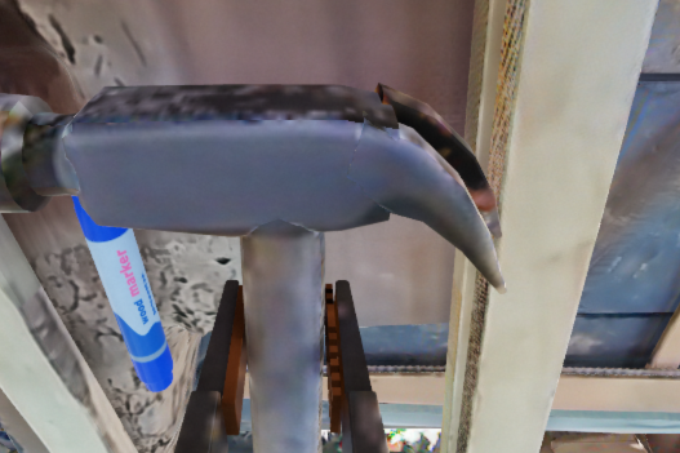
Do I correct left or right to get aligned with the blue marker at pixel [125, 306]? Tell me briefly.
Relative to my fingers, the blue marker at pixel [125, 306] is on my left.
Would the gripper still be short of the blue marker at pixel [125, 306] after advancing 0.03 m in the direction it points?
Yes.
